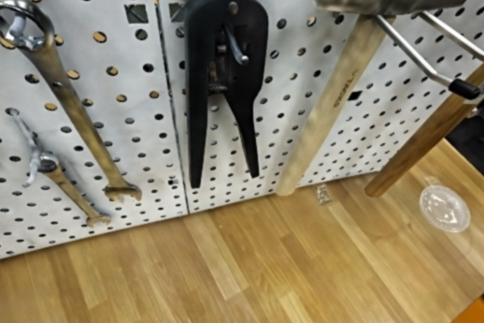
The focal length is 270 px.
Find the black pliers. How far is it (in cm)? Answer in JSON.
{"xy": [213, 51], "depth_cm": 18.4}
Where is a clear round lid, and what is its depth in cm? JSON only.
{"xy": [451, 210], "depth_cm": 48.2}
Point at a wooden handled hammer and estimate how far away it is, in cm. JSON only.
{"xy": [357, 56], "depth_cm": 19.9}
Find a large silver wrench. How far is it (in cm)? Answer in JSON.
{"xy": [44, 51], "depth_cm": 14.1}
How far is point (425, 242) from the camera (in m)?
0.472
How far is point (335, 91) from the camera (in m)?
0.228
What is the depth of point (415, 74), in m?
0.309
